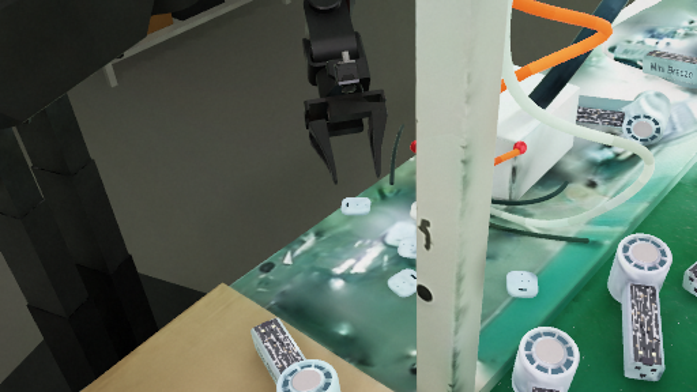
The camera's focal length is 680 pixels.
<question>How far into the scene is the metal support post @ 458,119, counting from the camera? I need it in centimetres.</question>
<answer>around 41.0 cm</answer>
<question>Which one is closer to the lens, the end plate @ 347,208 or the pale hose @ 572,128, in this image?</question>
<answer>the pale hose</answer>
<question>what depth is the white handheld fan @ 542,365 at
I need it in centimetres.</question>
<answer>around 59.3 cm</answer>
<question>Need depth of the spot at pixel 681,384 from the camera. I need it in centimetres.</question>
<answer>around 64.4 cm</answer>
